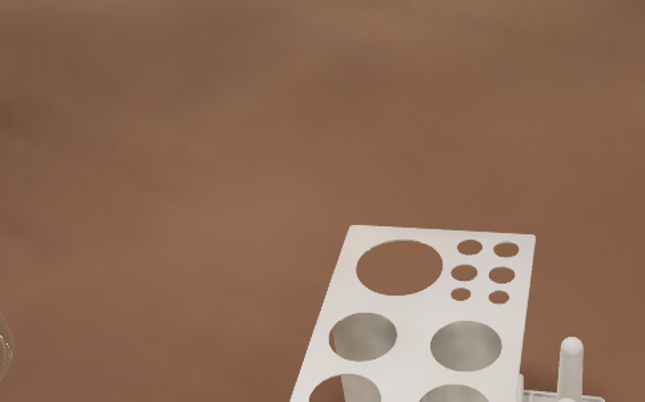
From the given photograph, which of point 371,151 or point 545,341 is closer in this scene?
point 545,341

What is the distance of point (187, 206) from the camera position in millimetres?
562

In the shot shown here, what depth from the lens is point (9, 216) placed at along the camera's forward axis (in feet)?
1.901

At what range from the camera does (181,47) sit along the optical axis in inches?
28.05

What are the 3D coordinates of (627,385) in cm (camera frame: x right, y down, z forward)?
(13.1, 8.0, 42.0)

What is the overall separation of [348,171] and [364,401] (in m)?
0.213

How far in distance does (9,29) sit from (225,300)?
391mm

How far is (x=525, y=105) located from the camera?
1.947ft

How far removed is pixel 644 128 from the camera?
56.0 cm

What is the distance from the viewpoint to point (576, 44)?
0.639 m

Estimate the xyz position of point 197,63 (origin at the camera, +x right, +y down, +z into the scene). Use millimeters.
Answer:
(-88, -98, 691)

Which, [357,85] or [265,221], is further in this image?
[357,85]

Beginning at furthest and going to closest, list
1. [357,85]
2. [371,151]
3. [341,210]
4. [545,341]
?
[357,85], [371,151], [341,210], [545,341]

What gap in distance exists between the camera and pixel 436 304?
0.339 meters

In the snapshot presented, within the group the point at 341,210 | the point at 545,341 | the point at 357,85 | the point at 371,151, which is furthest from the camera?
the point at 357,85

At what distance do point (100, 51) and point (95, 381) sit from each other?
0.333 meters

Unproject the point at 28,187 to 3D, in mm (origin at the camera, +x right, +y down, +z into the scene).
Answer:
(-182, -9, 601)

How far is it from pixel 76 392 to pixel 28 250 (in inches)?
4.75

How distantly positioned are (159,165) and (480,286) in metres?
0.304

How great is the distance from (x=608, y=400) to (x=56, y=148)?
0.384 meters

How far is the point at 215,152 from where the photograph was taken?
1.973 feet

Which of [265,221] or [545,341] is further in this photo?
[265,221]

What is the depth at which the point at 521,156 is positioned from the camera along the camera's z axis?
555mm
